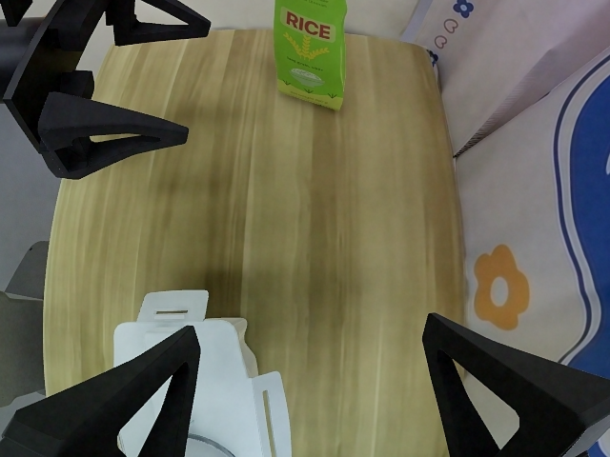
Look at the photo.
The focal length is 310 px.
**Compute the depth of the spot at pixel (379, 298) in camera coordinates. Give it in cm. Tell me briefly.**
Around 36.4 centimeters.

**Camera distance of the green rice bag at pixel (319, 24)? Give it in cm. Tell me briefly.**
Close to 26.2 centimeters.

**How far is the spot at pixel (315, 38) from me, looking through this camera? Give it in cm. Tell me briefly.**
About 28.1 centimeters.

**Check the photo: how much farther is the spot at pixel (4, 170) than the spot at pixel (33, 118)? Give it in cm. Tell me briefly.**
Estimated 99.4 centimeters.

